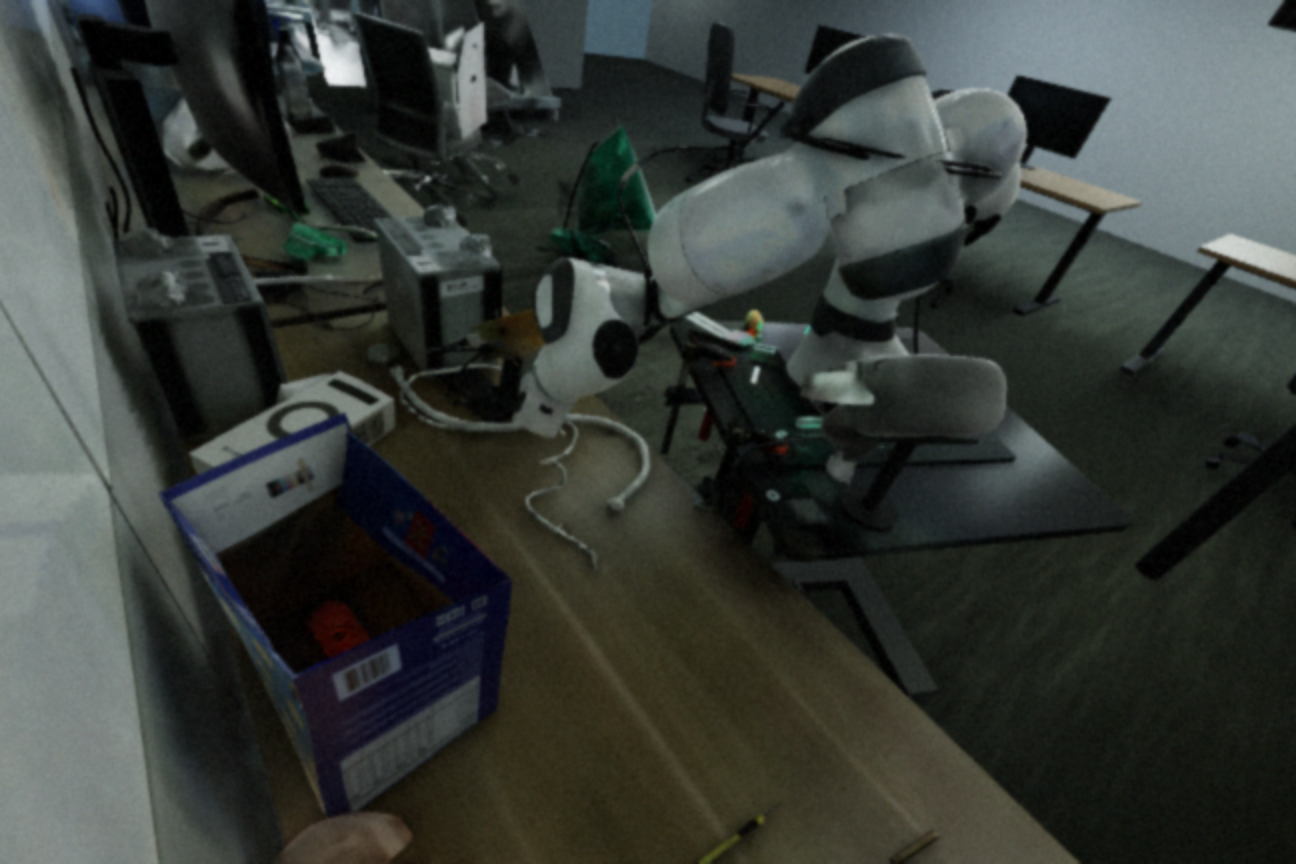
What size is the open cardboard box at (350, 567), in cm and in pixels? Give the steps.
True span ≈ 33.4 cm
Edges: (283, 438), (444, 747)
Span in pixels = √((444 - 283)² + (747 - 438)²) = 348 px
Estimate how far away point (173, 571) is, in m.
0.597
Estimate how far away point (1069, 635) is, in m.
1.724
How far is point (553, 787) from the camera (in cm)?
55.7
